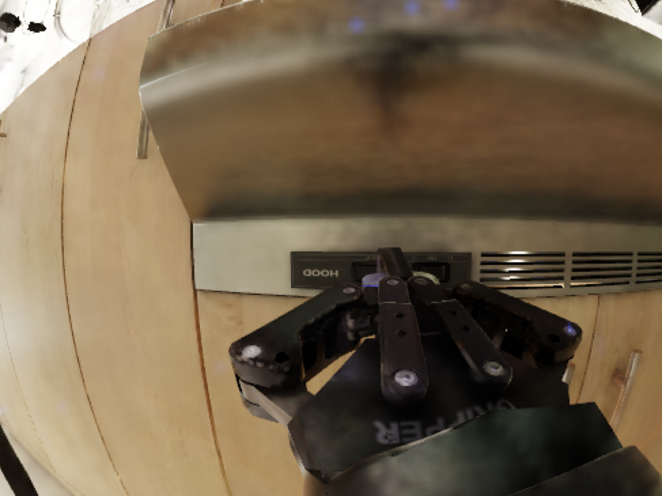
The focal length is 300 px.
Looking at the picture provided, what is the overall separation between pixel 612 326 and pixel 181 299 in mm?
429

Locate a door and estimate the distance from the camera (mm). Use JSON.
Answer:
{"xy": [41, 224], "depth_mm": 327}

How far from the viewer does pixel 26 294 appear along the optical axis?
1.160 ft

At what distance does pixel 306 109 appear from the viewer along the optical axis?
12.6cm

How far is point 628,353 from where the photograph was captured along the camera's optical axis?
0.634ft

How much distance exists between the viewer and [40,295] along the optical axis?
33.9cm

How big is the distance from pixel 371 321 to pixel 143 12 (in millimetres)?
471

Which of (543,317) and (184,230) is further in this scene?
(184,230)

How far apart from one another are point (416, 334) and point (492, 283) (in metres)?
0.167

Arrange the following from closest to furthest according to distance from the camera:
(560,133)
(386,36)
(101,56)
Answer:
1. (386,36)
2. (560,133)
3. (101,56)

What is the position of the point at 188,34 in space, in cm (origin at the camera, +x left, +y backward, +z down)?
(6.3, -10.2, -9.5)

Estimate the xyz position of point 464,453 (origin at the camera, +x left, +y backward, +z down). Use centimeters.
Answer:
(-1.9, -3.4, 3.0)

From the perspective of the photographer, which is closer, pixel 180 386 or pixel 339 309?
pixel 339 309

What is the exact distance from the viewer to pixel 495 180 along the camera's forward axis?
16.4 centimetres

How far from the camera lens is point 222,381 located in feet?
0.893

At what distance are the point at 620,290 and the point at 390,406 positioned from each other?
282 mm

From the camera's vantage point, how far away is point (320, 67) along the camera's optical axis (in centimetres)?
10.2

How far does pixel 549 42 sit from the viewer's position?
0.247 ft
